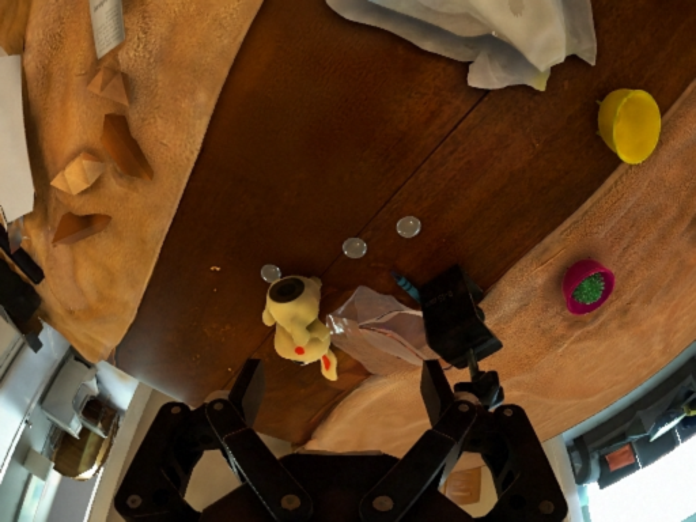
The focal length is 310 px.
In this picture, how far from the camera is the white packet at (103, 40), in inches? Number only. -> 5.4
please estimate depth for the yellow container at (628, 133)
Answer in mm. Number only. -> 167
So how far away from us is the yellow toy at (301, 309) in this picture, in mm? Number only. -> 246
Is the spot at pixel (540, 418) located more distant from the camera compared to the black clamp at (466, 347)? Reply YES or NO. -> YES
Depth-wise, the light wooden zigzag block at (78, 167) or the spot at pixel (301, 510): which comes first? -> spot at pixel (301, 510)
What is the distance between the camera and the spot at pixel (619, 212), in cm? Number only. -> 21.1
